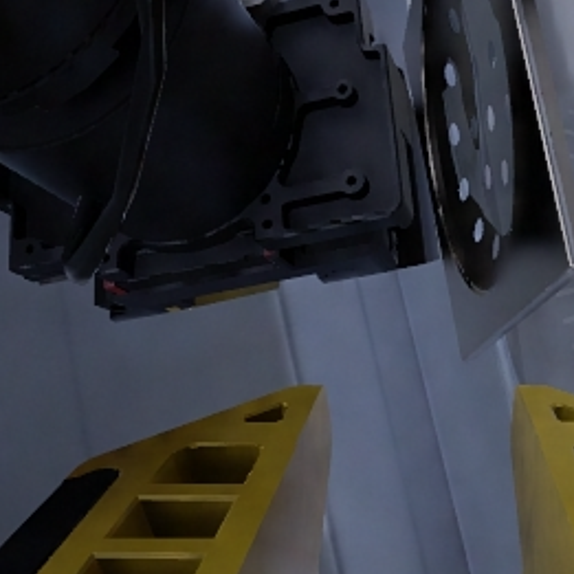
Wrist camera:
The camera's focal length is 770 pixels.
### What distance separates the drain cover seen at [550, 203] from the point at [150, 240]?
96mm.

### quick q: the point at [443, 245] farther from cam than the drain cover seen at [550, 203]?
Yes.

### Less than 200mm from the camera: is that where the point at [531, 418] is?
Yes.

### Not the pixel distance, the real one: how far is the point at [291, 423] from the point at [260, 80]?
85mm.

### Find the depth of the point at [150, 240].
183mm.

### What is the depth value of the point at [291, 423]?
104mm.

